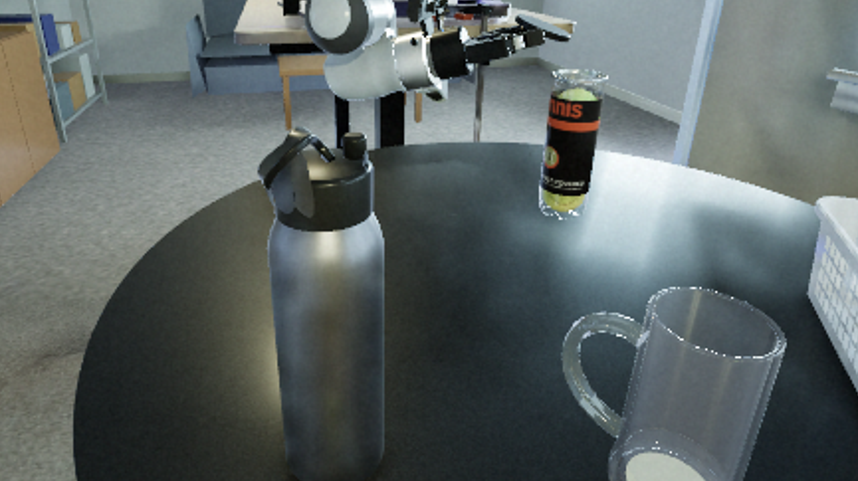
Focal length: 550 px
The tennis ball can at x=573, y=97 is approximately 7.0 cm in width.
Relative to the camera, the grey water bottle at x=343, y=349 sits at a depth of 36.4 cm.
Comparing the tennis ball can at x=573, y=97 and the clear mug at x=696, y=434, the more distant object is the tennis ball can.
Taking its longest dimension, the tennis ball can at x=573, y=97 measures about 22.5 cm.
